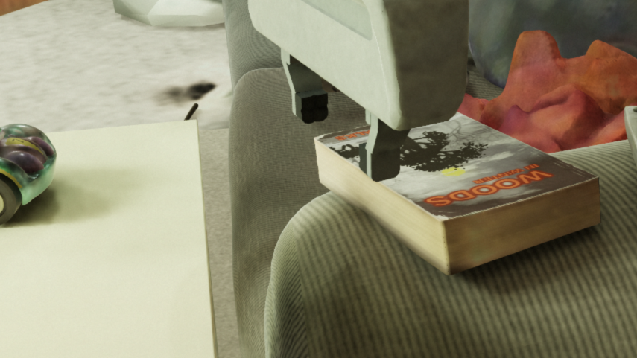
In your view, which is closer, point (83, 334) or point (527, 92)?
point (83, 334)

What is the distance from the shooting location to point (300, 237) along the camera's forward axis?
65.4 cm

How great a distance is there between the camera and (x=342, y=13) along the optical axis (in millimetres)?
513

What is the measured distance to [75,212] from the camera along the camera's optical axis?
505 millimetres

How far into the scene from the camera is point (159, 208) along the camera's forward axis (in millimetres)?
505

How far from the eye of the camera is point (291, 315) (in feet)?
1.97

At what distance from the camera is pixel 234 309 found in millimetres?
1781

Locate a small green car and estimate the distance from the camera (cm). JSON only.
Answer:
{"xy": [5, 173], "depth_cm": 48.5}

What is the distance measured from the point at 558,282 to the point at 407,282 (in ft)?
0.28

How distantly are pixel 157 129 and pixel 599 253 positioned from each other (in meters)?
0.27

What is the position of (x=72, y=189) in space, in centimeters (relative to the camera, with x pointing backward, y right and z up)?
(-52.9, -12.8, -0.5)

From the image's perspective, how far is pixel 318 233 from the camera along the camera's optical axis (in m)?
0.64

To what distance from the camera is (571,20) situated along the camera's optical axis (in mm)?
1442

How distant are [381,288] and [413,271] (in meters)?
0.02

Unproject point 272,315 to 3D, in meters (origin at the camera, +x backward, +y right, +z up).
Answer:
(-0.665, -0.030, -0.090)

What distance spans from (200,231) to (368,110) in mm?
103

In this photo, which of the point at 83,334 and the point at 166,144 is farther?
the point at 166,144

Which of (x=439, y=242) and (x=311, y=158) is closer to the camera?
(x=439, y=242)
